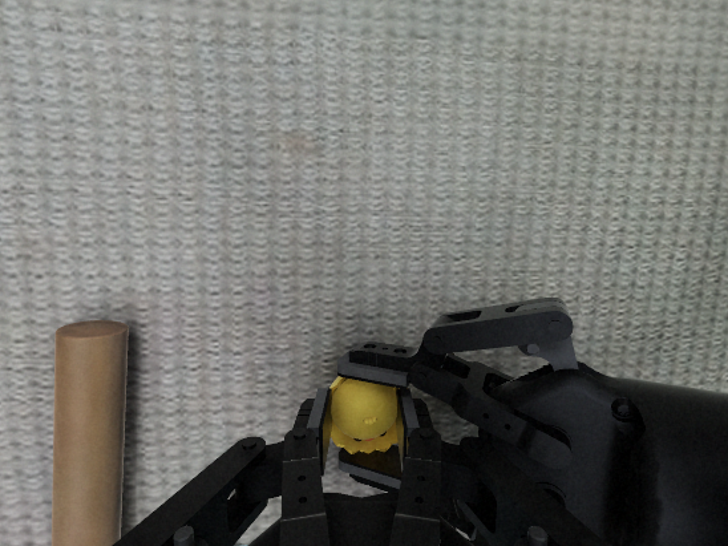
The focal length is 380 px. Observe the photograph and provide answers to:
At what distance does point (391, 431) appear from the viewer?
21.2 cm

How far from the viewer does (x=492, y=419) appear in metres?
0.157

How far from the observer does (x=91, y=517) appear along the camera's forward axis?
0.604 feet

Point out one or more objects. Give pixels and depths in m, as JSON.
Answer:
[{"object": "brown wooden rolling pin", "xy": [97, 494], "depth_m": 0.184}, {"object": "small yellow toy", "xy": [363, 400], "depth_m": 0.180}]

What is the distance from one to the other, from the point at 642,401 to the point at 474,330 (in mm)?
63

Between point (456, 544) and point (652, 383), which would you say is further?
point (652, 383)

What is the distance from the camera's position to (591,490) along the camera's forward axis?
0.151 meters

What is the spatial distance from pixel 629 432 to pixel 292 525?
124 mm

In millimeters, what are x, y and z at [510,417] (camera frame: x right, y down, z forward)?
(59, 58, 153)

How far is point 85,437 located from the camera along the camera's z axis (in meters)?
0.176

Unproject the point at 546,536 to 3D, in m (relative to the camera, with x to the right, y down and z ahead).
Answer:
(0.050, 0.072, 0.106)

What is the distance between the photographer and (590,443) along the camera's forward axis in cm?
14.9

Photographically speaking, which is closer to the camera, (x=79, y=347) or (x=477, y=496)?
(x=477, y=496)

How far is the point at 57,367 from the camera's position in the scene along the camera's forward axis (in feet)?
0.562

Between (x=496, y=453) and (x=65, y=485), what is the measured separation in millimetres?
190

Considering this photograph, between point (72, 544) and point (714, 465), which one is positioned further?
point (72, 544)

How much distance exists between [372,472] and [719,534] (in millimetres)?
129

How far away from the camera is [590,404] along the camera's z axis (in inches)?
5.76
